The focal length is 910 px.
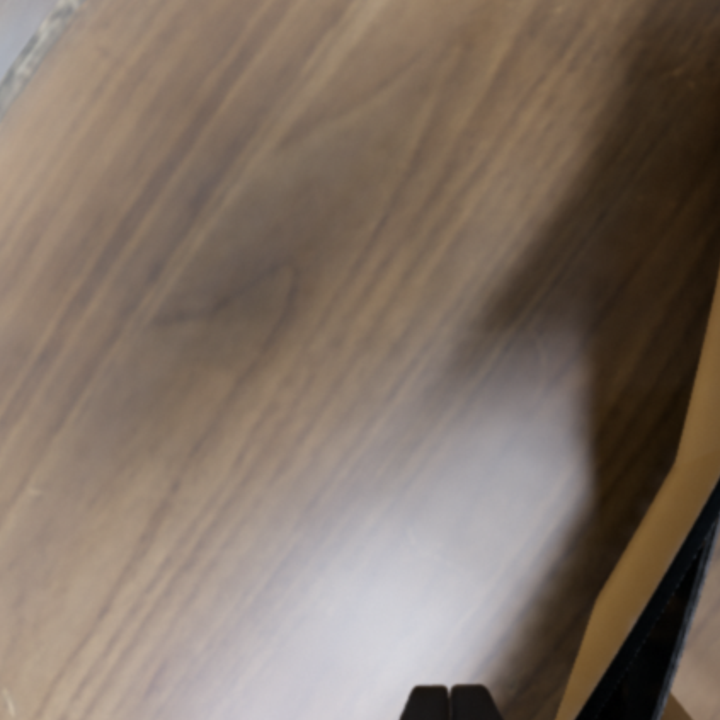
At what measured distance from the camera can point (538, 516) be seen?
228 millimetres

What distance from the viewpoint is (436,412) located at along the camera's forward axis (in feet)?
0.748

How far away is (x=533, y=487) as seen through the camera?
8.96 inches

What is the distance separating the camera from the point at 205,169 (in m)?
0.227

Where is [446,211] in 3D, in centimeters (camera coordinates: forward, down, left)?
(22.4, -3.7, -2.2)

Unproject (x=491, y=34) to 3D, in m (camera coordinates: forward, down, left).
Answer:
(0.220, -0.083, -0.033)

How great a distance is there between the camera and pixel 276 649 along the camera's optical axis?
235mm

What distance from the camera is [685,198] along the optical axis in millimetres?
219

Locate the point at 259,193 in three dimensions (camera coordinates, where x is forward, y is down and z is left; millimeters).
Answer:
(227, -42, 26)

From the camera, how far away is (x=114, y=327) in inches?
9.14

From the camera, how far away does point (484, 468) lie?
228 millimetres

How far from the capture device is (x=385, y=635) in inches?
9.18
